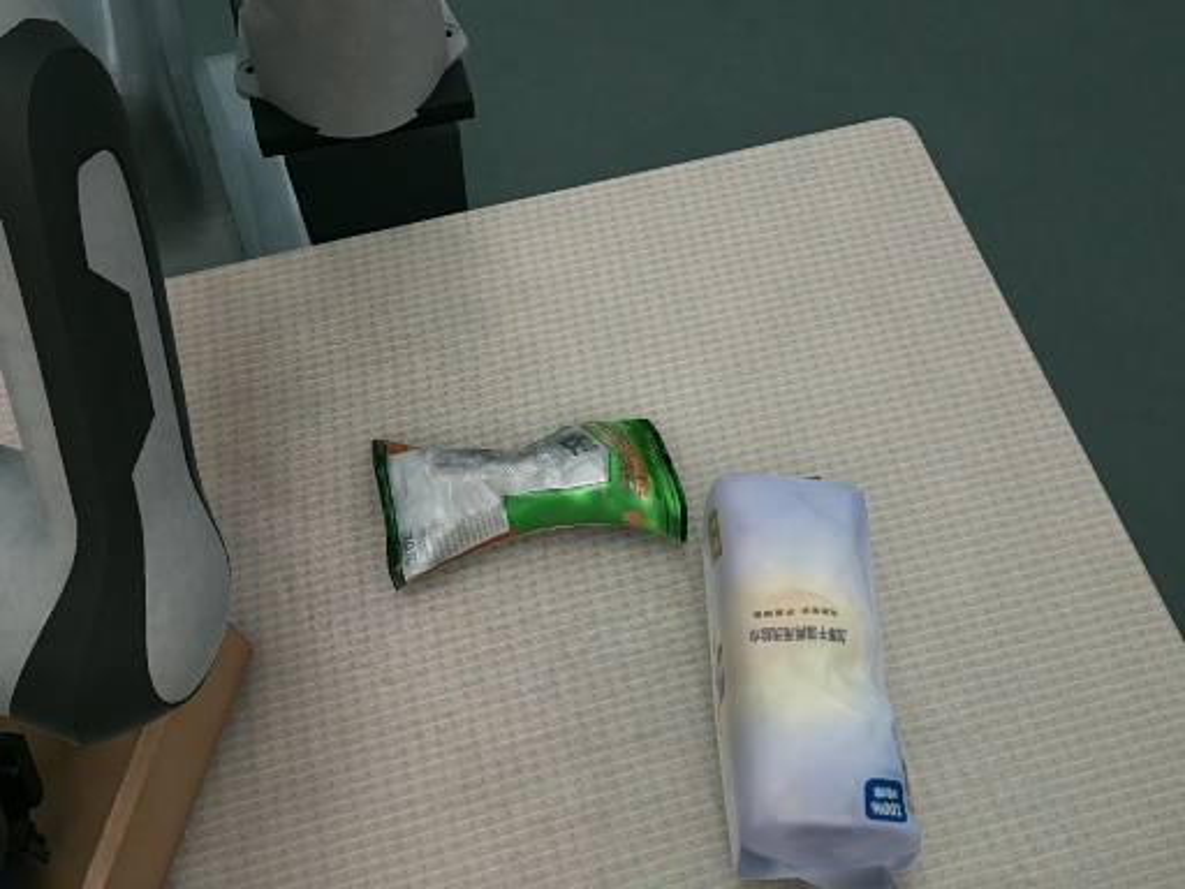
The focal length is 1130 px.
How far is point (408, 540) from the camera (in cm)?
72.5
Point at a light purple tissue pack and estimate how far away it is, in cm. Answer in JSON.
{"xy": [811, 677], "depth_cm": 61.5}
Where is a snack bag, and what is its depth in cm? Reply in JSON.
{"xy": [436, 503], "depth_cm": 72.8}
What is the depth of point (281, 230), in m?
1.273
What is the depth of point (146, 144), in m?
0.922
